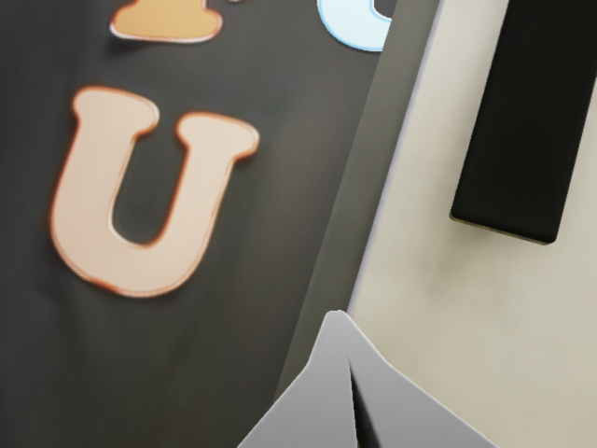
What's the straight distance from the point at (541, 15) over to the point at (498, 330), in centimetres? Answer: 10.3 cm.
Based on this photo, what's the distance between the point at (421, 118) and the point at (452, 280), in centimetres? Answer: 6.1 cm.
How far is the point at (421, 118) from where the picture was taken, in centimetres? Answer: 19.9 cm.
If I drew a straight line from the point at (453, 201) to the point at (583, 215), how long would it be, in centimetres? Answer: 6.0 cm.
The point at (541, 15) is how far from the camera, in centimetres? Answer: 16.3 cm.
